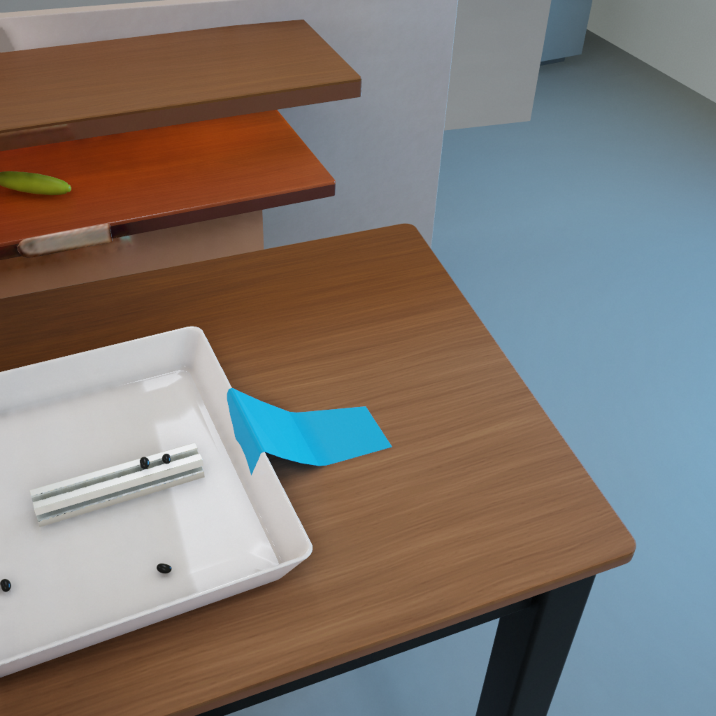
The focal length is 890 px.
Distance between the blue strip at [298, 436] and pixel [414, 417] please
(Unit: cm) The distance is about 10.0 cm.
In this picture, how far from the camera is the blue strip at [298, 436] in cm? Close to 71.0 cm.
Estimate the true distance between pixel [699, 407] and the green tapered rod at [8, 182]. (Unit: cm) I'd say 137.4 cm.
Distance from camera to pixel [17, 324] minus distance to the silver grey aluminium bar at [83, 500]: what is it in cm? Pixel [17, 324] is farther by 17.3 cm.
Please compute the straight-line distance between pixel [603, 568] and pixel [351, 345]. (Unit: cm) Straight line: 29.5 cm.
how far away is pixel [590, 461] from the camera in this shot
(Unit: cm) 171.5 cm.
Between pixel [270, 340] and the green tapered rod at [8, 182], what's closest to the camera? I'd say pixel [270, 340].
